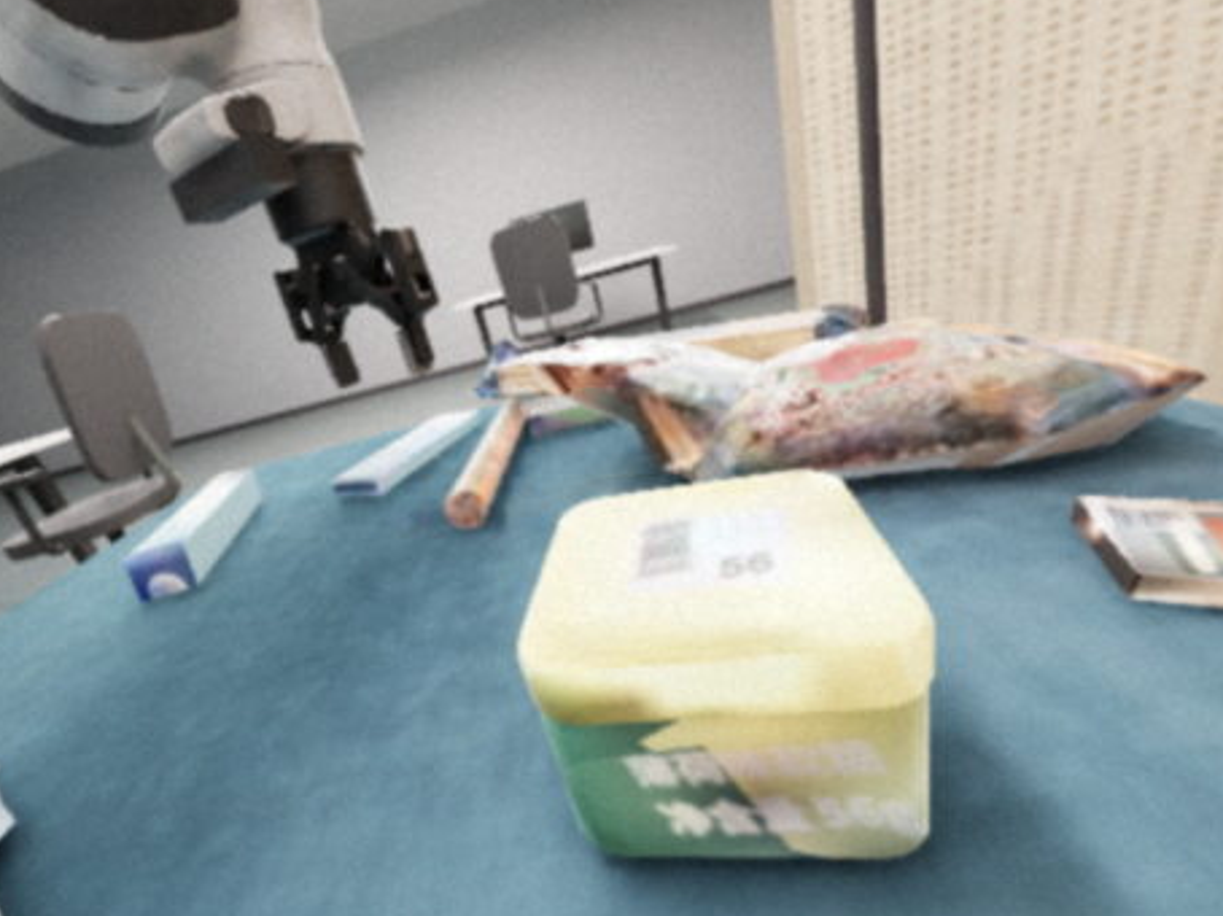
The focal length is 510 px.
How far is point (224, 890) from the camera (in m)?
0.137
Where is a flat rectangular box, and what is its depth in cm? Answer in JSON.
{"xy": [1151, 564], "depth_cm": 14.4}
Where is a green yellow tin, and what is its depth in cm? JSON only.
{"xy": [736, 798], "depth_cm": 10.4}
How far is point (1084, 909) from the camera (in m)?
0.092
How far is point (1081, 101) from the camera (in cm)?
64.0
